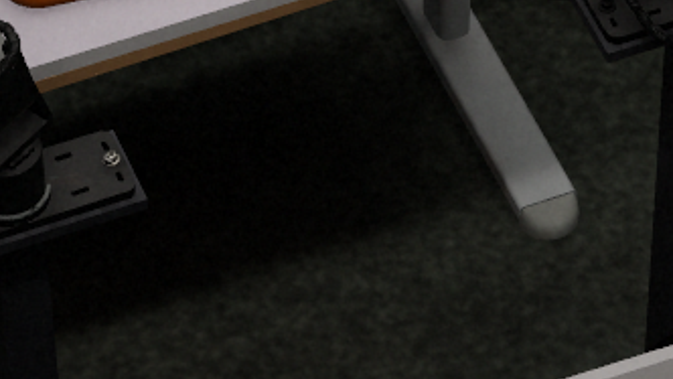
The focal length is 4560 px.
What is the direct line distance between the surface at <76, 373> and the surface at <503, 351>? I need it in cm. Digits only.
42
What is the direct line distance between the surface at <59, 262> and the surface at <363, 313>? I need it in cm. Digits only.
31
What is the direct line distance between the surface at <108, 167> and the surface at <357, 203>? I need it in cm. Digits only.
87
The surface at <503, 351> or the surface at <108, 167>: which one is nearer the camera?
surface at <108, 167>
So how far away from us is the surface at <59, 262> in this picture? I need it in cm. Digits only.
451
Range to the surface at <363, 313>? I need it in cm. Digits only.
446
Depth of the surface at <76, 373> from the viewer? I need it in cm. Digits only.
442
camera to the surface at <361, 23> distance pls
I need it in cm. Digits only.
471
